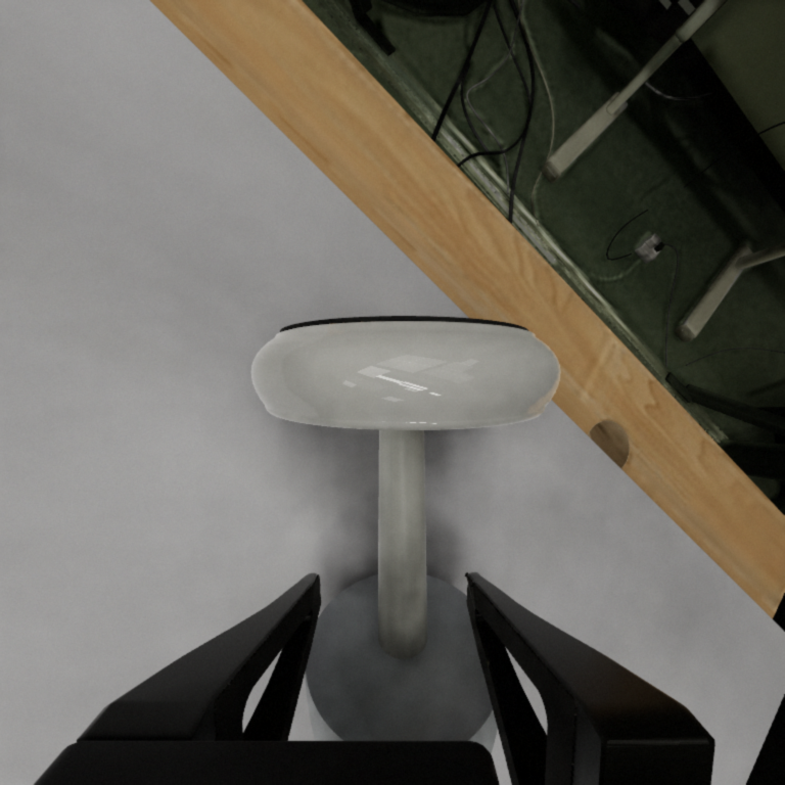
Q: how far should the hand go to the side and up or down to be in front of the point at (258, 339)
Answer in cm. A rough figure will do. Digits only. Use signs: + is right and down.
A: (-8, -11)
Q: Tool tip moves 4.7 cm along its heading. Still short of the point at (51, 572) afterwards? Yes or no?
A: no
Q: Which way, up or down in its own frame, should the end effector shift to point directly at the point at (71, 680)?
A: down
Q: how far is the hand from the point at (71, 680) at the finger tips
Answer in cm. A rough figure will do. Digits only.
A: 18
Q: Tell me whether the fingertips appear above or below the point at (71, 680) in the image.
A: above
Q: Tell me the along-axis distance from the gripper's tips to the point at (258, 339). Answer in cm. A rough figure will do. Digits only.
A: 6
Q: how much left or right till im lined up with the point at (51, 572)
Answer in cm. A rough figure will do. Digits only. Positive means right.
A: -17
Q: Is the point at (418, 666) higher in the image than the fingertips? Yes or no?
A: no
